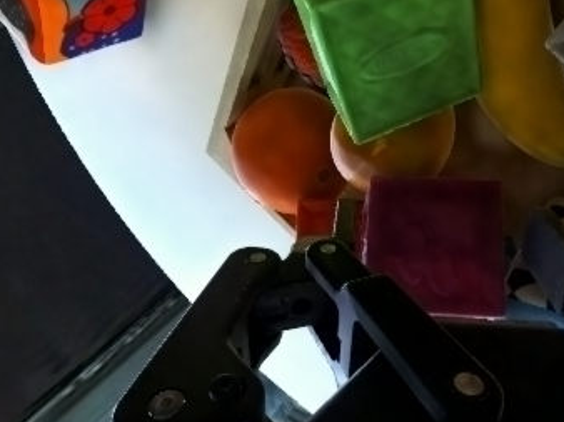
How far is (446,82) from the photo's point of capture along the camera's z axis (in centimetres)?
15.3

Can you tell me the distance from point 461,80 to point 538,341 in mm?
103

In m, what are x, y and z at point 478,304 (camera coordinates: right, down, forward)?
(0.075, 0.036, 0.157)

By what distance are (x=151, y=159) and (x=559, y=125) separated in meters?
0.417

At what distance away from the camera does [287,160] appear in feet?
0.733

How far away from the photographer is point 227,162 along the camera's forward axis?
28.4cm

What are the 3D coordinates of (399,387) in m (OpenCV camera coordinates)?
(0.022, 0.032, 0.078)

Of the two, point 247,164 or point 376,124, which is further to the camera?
point 247,164

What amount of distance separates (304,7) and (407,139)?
68 mm

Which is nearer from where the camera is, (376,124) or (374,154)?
(376,124)

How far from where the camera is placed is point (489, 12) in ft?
0.455

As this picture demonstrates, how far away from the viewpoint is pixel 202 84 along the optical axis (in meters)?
0.350

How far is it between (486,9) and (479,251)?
3.52 inches

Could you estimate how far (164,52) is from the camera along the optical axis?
36.0 cm

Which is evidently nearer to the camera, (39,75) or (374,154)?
(374,154)

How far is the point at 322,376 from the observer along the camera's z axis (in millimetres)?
532

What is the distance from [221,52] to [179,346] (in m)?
0.264

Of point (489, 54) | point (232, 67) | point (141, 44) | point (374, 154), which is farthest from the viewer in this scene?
point (141, 44)

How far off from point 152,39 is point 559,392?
0.364 m

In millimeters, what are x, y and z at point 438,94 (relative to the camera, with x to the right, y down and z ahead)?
(59, -44, 155)

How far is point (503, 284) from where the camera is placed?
0.510 ft

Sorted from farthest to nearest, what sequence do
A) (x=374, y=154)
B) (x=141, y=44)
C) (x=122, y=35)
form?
(x=141, y=44) → (x=122, y=35) → (x=374, y=154)

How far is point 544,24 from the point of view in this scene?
13.9 cm
